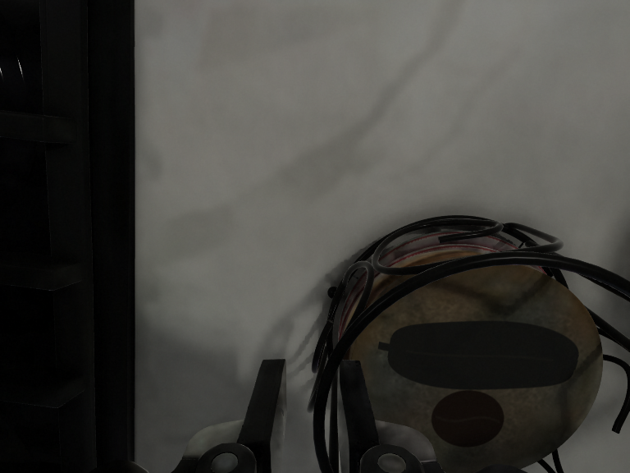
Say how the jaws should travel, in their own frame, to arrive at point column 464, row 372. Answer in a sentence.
You'd move 6.1 cm right, 1.3 cm down and 3.1 cm forward.
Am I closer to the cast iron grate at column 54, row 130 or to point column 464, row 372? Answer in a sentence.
Point column 464, row 372 is the closer one.
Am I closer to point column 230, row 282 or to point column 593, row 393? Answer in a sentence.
Point column 230, row 282 is the closer one.
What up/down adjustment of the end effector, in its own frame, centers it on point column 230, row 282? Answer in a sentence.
The gripper's vertical error to point column 230, row 282, expressed in its own frame, is 1.0 cm up.
